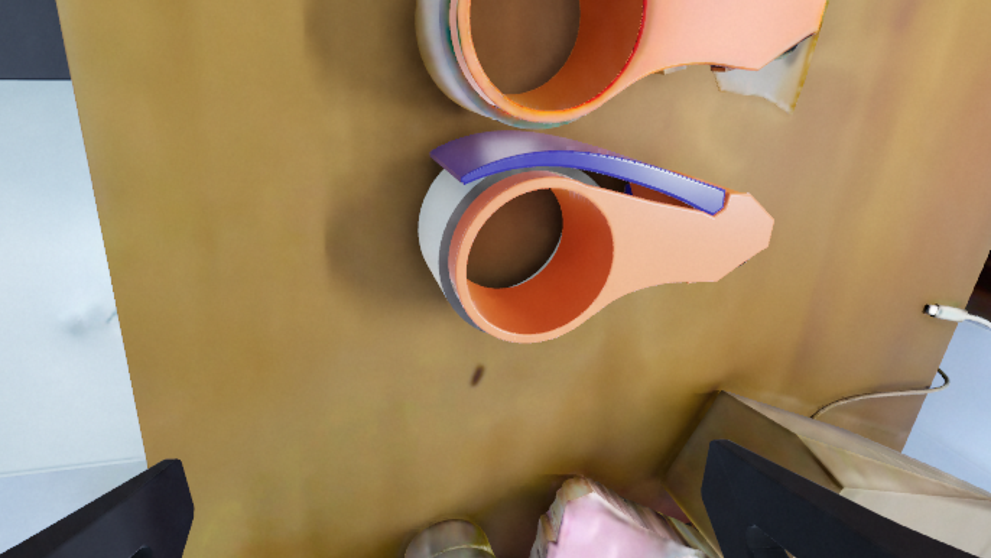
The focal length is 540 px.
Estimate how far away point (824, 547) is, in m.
0.072
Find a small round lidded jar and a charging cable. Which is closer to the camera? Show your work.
Small round lidded jar: pixel (438, 538), depth ≈ 33.7 cm
Charging cable: pixel (962, 314), depth ≈ 37.8 cm
Comparison: 33.7 < 37.8
Closer: small round lidded jar
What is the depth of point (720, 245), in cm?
24.8
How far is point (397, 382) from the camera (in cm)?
30.6
